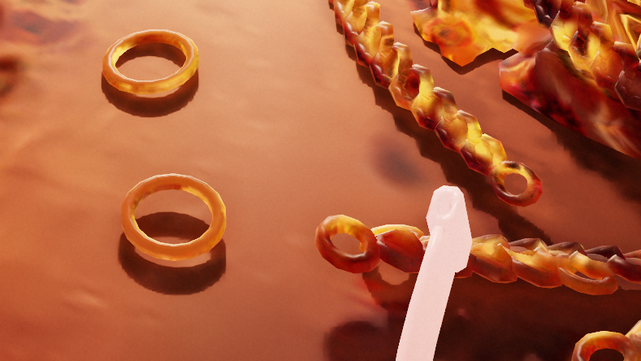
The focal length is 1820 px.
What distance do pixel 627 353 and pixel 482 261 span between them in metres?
0.045

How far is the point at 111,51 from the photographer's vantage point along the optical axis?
54.5cm

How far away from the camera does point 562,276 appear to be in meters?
0.482

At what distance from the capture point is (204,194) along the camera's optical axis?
1.640 ft

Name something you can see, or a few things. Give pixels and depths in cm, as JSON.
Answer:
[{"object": "loose gold ring", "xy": [163, 250], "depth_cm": 48.7}, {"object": "pink strap", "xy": [446, 206], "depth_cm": 47.1}]

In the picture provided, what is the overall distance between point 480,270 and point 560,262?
22 millimetres

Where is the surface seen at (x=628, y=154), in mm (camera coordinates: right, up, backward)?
(90, 7, -527)

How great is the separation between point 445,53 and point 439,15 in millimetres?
16

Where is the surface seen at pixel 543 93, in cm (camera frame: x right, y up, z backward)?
(6.6, 2.6, -53.9)

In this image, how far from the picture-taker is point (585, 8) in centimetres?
53.5

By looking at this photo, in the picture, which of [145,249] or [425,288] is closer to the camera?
[425,288]

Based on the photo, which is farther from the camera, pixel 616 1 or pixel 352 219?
pixel 616 1

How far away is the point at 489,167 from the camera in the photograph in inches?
20.15

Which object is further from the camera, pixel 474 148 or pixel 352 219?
pixel 474 148

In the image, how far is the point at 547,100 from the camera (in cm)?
53.8

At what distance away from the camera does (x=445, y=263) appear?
1.531 ft

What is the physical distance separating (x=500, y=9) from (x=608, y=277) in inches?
4.53

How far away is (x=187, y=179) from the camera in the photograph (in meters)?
0.502
